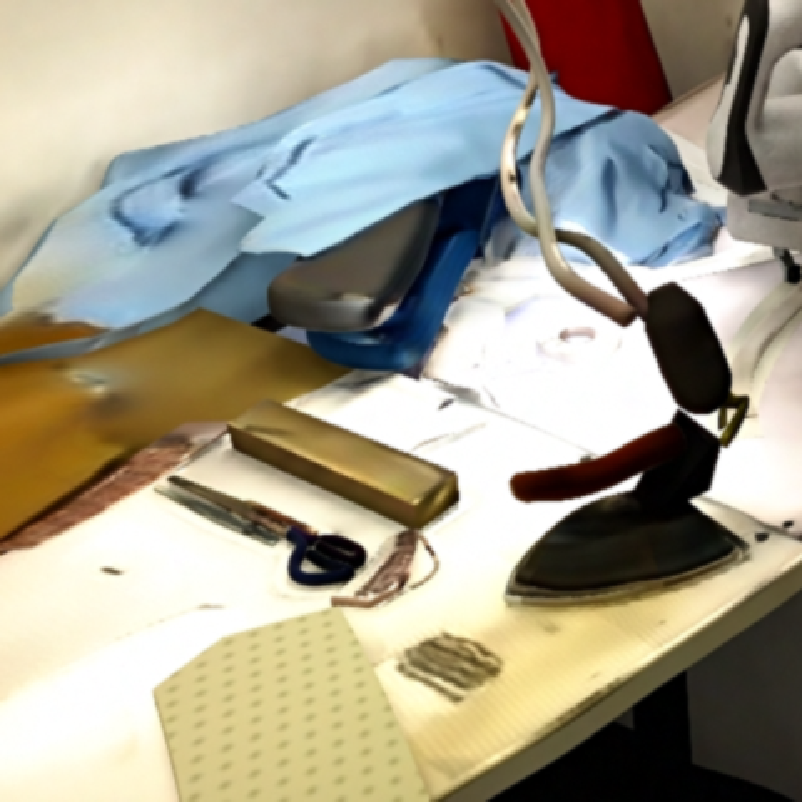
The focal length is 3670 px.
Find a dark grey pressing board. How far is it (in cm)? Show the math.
Location: (353, 309)
Edge pixels: (372, 223), (428, 347)
Apparent size = sqrt((428 - 372)^2 + (347 - 223)^2) = 136 px
True size: about 14.5 cm
Distance = focal length * true size / apparent size = 3670 * 14.5 / 136 = 391.3 cm
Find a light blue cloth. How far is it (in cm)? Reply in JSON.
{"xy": [331, 189], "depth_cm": 399.3}
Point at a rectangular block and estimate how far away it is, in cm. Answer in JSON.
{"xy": [418, 488], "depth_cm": 359.0}
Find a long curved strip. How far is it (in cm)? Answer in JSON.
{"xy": [771, 351], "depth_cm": 396.0}
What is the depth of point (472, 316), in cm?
404.4
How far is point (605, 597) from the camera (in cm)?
344.2
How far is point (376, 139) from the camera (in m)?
4.063
